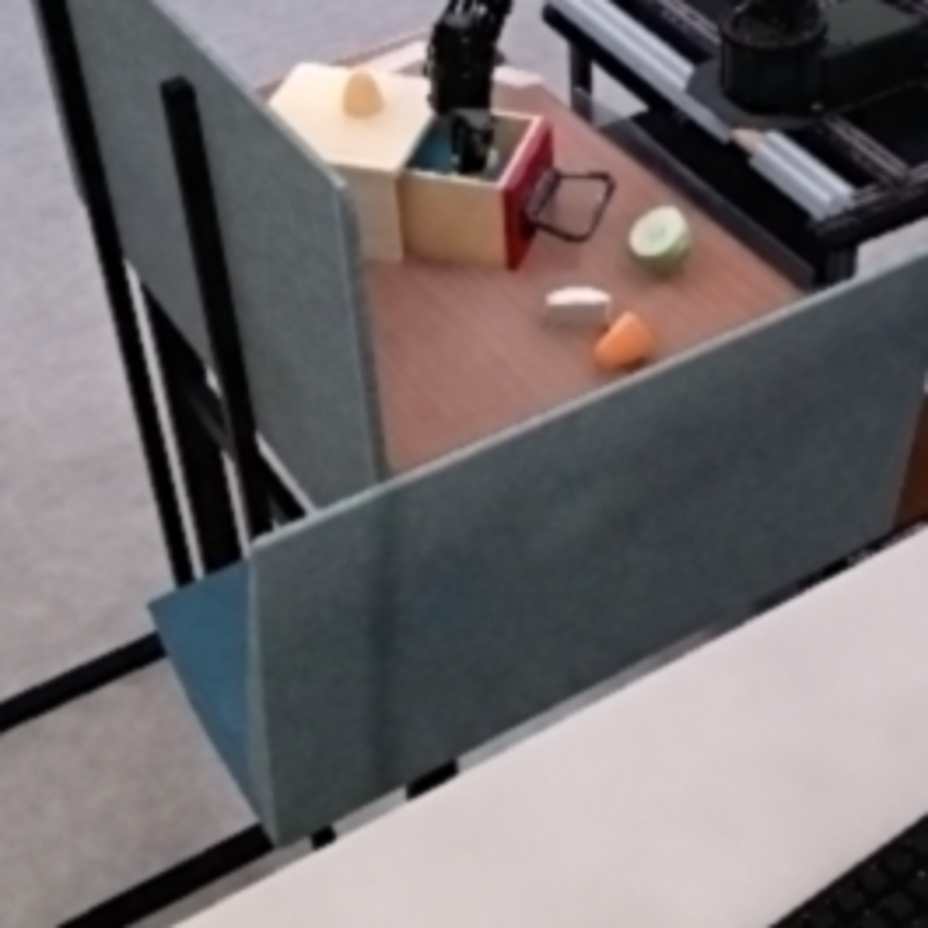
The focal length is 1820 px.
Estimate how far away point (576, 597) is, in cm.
140.6
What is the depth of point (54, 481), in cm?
234.3
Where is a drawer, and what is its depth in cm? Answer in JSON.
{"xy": [467, 208], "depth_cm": 153.2}
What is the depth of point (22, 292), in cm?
266.5
